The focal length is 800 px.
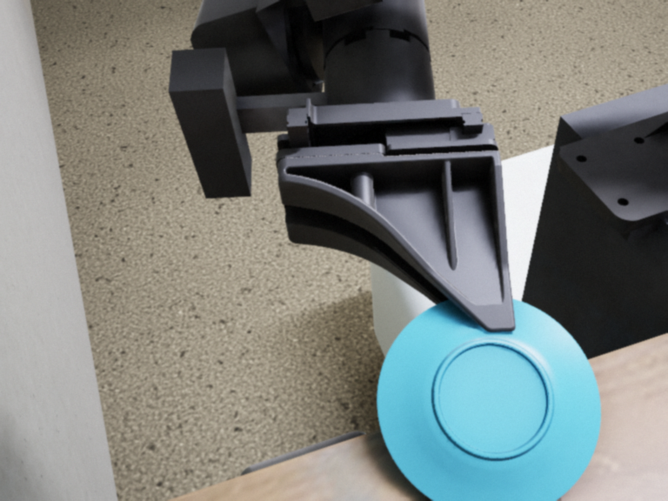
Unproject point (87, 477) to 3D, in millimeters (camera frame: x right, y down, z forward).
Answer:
(-321, 295, 1043)

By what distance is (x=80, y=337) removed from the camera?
135.7 centimetres

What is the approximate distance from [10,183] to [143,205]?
0.625 m

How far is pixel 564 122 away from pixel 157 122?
5.017 feet

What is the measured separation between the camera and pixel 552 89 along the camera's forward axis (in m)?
1.940

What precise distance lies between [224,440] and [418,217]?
1.036 meters

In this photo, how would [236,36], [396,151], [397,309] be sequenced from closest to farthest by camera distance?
[396,151], [236,36], [397,309]

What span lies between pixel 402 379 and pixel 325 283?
120.3 cm

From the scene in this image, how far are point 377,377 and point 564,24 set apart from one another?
4.017ft

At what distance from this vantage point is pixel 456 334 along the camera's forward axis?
0.345 m

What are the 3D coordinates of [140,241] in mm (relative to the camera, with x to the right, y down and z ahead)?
(-397, -19, 1644)

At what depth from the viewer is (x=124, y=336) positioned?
147.9 centimetres

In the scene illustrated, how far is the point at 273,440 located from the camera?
4.330ft

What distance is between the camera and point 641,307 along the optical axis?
49.0 centimetres

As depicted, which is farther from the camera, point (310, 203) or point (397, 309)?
point (397, 309)

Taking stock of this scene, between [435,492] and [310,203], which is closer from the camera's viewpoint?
[435,492]

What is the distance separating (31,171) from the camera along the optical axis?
52.46 inches

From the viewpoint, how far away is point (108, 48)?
2138 millimetres

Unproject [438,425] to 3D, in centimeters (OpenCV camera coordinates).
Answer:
(4.3, 7.2, 33.1)

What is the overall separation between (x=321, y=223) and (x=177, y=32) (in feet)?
6.315

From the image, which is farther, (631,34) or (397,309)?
(631,34)

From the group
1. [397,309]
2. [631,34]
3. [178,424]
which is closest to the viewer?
[397,309]

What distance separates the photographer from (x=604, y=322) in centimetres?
53.7
